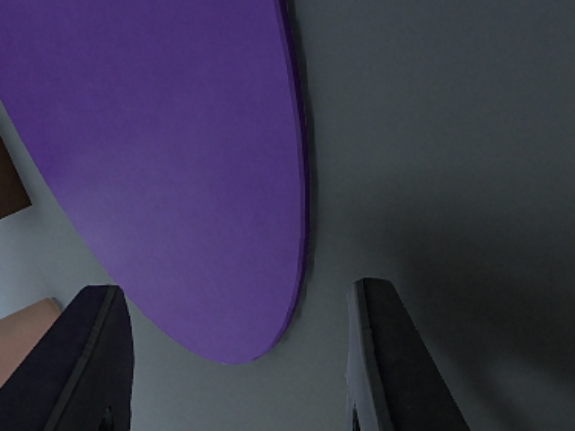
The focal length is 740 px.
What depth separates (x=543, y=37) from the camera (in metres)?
0.066

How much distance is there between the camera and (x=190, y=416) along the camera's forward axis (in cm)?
23.8

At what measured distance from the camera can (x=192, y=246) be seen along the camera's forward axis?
0.520ft

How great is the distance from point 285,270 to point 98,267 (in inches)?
5.69

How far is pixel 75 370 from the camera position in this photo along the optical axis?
0.077 metres

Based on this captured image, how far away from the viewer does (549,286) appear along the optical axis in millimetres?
79

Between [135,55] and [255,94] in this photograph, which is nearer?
[255,94]

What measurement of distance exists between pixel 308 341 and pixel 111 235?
3.69 inches

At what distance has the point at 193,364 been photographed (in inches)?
8.19

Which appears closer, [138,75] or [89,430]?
[89,430]

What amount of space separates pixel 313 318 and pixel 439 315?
0.036m

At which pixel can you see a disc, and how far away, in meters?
(167, 100), 0.135 meters

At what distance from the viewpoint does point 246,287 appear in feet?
0.470

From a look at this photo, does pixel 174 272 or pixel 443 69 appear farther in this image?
pixel 174 272

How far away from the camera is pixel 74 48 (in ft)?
0.544

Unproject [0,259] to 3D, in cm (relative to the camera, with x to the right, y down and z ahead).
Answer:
(-18.8, 2.9, 48.7)

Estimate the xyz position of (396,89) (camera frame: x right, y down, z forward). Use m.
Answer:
(0.012, -0.014, 0.085)

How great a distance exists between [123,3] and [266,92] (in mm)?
43
